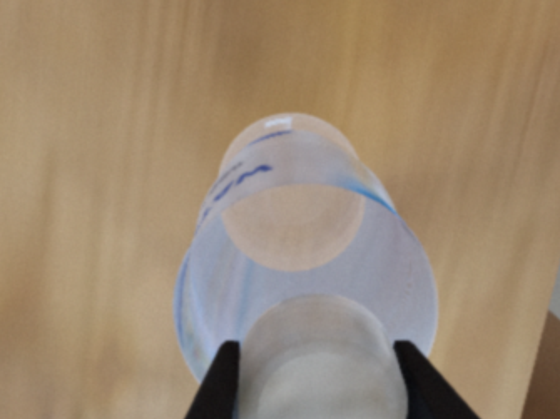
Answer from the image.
How far from the camera would you say pixel column 305, row 384 is? Roughly is fine. -> 11 centimeters
Which one is more in the foreground, pixel column 259, row 159 or pixel column 370, row 376? -> pixel column 370, row 376
Can you estimate how far pixel column 305, row 384 is from pixel column 259, row 159? Roughly is fine. -> 9 centimeters
Compute the depth of pixel column 415, row 399 in camera coordinates. Roughly is fine. -> 11 centimeters
How far away does pixel column 285, row 346 sit from the point where this was shot? Roughly is fine. -> 11 centimeters
How far is pixel column 415, row 394 from me, looking through this camera? Roughly is fine. -> 11 centimeters
From where this photo was taken, how far away is pixel column 447, row 414? Roughly is fine. -> 10 centimeters
